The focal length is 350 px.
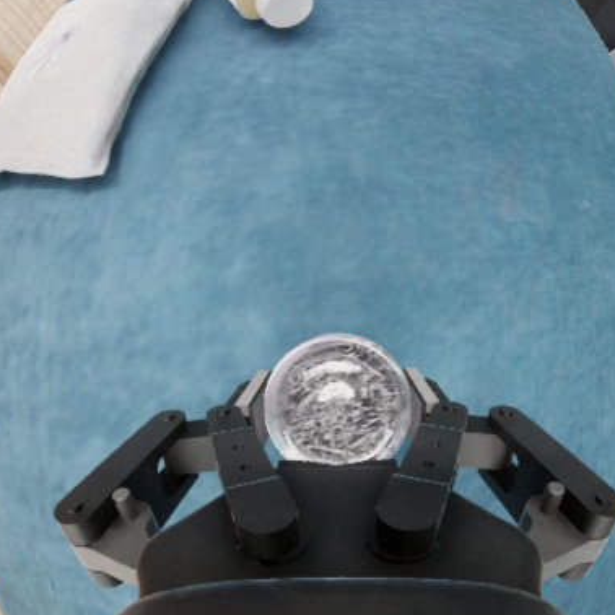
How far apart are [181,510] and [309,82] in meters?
0.297

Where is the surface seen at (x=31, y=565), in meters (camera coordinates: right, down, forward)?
(-0.256, 0.213, 0.186)

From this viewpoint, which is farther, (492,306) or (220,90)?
(220,90)

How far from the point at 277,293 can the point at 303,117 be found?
0.122m

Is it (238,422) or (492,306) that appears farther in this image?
(492,306)

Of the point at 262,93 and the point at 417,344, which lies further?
the point at 262,93

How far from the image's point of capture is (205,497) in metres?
0.184

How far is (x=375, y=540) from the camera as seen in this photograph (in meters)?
0.055

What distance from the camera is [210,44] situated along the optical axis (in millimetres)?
239

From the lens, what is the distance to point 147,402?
0.642 ft

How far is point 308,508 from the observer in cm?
6.7

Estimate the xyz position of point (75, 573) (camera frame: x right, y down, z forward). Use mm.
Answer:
(-194, 200, 182)

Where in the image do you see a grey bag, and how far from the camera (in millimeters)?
(30,127), 209 millimeters

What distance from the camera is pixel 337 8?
235 millimetres

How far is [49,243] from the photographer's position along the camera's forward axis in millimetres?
222

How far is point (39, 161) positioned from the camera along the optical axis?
21.1cm

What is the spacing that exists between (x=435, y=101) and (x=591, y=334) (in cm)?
19.2

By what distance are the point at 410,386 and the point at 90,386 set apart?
0.200 meters
